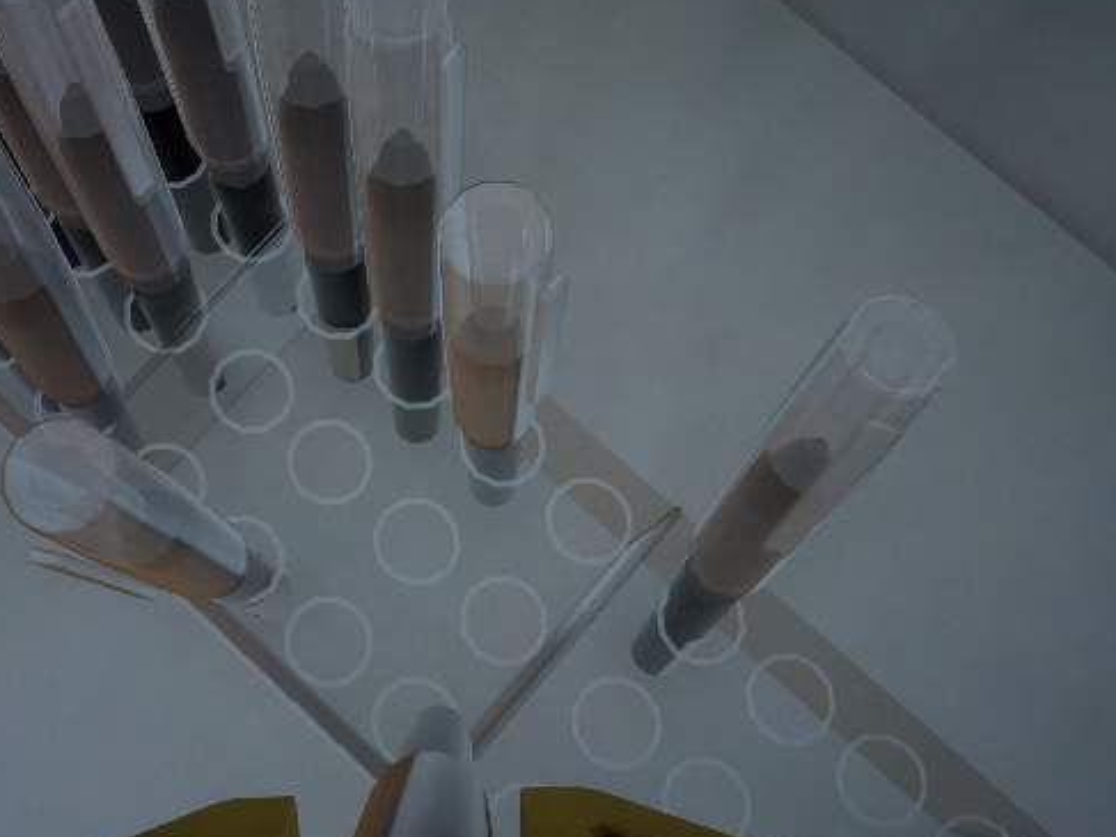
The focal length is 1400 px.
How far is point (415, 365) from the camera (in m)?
0.214
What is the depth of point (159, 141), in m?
0.221
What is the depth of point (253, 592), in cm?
20.8
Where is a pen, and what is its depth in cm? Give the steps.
Location: (90, 145)
Edges: (46, 148), (137, 105)
Size in the image = sqrt((137 - 46)**2 + (148 - 105)**2) = 101 px
True size ~ 1.1 cm
Depth = focal length * true size / size in the image = 1400 * 1.1 / 101 = 15.2 cm
